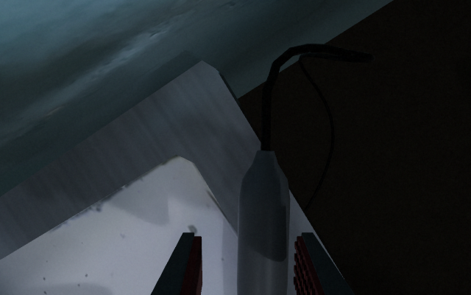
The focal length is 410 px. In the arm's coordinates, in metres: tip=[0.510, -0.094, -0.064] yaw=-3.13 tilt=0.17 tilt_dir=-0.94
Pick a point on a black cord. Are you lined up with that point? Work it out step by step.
Black cord: at (326, 48)
Going straight down, the gripper lands at: (250, 249)
Offset right in the picture ≈ 0.037 m
Offset up in the picture ≈ 0.095 m
Picture right, in the arm's axes = (cos(yaw), sin(yaw)) = (cos(-3.13), sin(-3.13)) = (-1.000, -0.012)
Picture up, in the arm's axes = (-sin(yaw), cos(yaw)) = (0.012, -1.000)
Move = offset right · picture right + offset up · picture up = 0.037 · (-1.000, -0.012) + 0.095 · (0.012, -1.000) = (-0.036, -0.095) m
Goal = tip + move = (0.510, -0.094) + (-0.036, -0.095) = (0.474, -0.189) m
Distance to move = √((-0.036)² + (-0.095)²) = 0.102 m
Lined up (within 0.02 m)? 0.102 ≥ 0.02, so no
